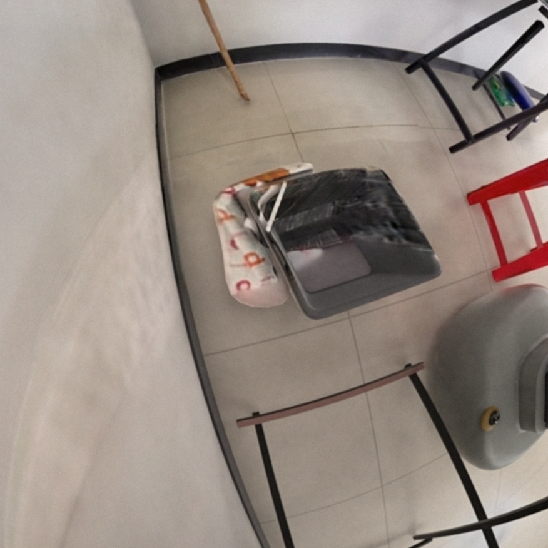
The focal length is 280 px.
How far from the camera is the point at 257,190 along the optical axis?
51.0 cm

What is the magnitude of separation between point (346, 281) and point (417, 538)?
104.5 cm

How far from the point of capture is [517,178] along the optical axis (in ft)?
1.954

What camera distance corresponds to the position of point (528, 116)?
21.15 inches

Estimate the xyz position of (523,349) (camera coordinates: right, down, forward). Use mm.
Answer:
(663, 193, 501)

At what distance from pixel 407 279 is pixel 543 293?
536 millimetres

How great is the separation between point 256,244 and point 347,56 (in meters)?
1.005

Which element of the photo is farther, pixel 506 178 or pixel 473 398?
pixel 506 178

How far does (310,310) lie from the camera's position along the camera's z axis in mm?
484

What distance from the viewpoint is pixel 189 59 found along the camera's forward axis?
29.93 inches

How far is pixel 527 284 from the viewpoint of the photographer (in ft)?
1.967

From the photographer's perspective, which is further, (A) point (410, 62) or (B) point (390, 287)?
(A) point (410, 62)

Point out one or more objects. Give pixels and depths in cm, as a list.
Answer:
- black lined waste bin (371,256): 68.9 cm
- wooden stick (228,62): 67.2 cm

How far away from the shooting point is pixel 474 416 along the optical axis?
0.503 metres

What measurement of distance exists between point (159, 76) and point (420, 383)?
4.418ft

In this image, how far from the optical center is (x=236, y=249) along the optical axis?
0.541 metres

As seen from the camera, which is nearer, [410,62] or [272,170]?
[272,170]

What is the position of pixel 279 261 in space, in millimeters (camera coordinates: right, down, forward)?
(10, -24, 506)
